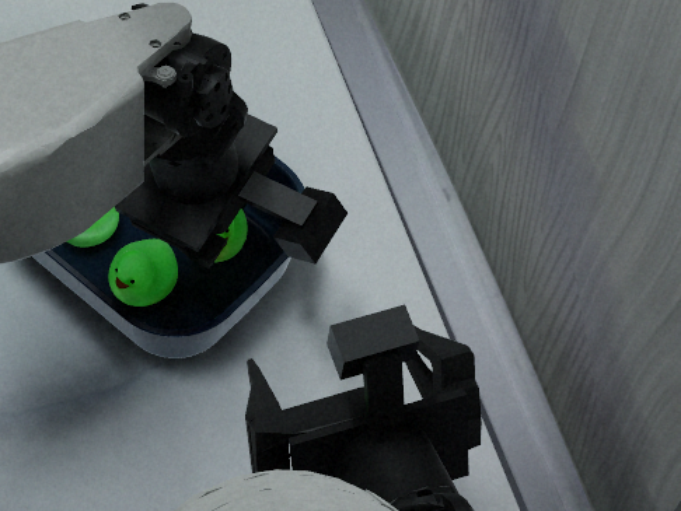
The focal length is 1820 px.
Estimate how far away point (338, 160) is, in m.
1.373
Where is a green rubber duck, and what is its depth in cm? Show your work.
Location: (136, 273)
Endpoints: (109, 281), (177, 264)
Apparent span = sqrt((177 - 109)**2 + (281 - 264)**2) = 70 px
Actual span ~ 5.0 cm
Depth = focal length * actual span / apparent span = 1820 * 5.0 / 70 = 130.0 cm
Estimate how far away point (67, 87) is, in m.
1.029
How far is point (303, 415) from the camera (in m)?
1.009
